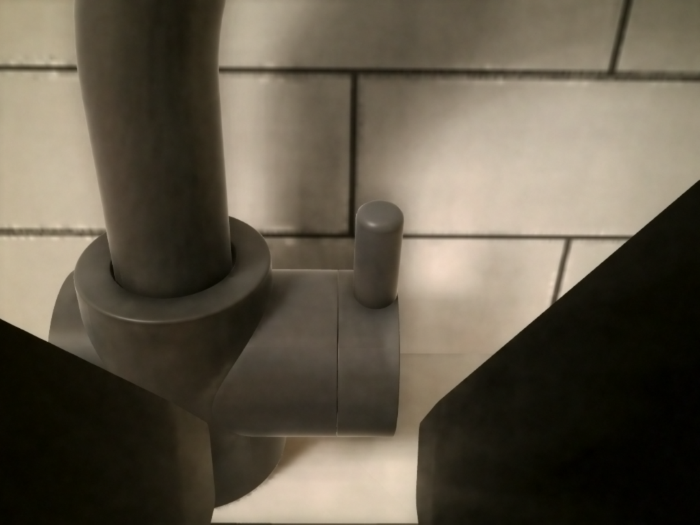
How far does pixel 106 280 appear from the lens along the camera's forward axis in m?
0.125

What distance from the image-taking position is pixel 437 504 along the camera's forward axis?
0.068 metres

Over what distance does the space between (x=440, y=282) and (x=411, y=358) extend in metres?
0.023

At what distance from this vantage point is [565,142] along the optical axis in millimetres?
149

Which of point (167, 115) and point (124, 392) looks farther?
point (167, 115)

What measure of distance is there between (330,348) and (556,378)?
9.5cm

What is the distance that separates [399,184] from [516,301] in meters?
0.043

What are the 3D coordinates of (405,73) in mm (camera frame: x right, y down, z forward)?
(11, -36, 140)

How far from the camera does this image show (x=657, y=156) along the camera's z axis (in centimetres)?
15.1

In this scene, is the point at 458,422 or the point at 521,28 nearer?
the point at 458,422

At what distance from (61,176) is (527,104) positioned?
0.315ft

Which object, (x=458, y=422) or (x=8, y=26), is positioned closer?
(x=458, y=422)

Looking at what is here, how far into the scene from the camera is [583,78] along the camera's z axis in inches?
5.55

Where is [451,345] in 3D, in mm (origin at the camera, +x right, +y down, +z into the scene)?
(25, 20, 180)

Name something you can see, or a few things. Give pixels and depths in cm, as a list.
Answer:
- tap lever [358,385]: 12.8 cm
- tap spout [173,46]: 9.8 cm

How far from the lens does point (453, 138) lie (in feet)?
0.486

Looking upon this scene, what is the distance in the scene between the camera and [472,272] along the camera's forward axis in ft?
0.550

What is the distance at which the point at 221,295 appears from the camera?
12.2 cm
